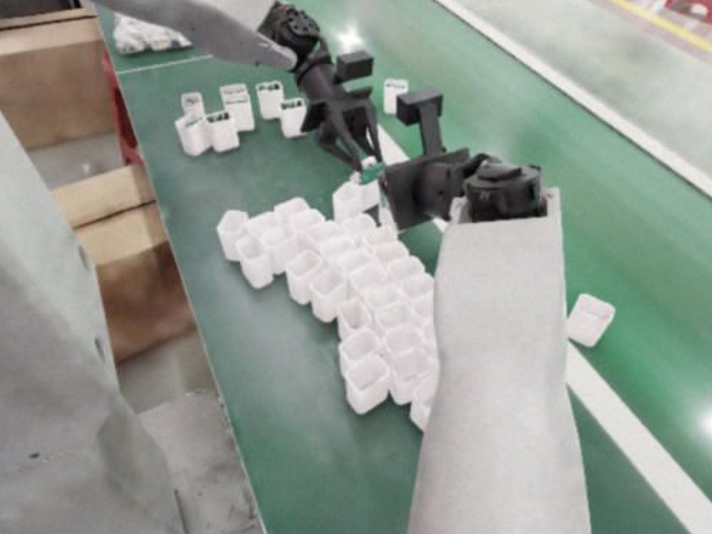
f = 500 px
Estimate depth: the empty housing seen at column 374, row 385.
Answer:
50.1 cm
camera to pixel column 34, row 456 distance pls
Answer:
46.8 cm
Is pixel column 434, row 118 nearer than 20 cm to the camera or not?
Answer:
No
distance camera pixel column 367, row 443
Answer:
51.6 cm
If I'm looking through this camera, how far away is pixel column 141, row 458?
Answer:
72.1 cm
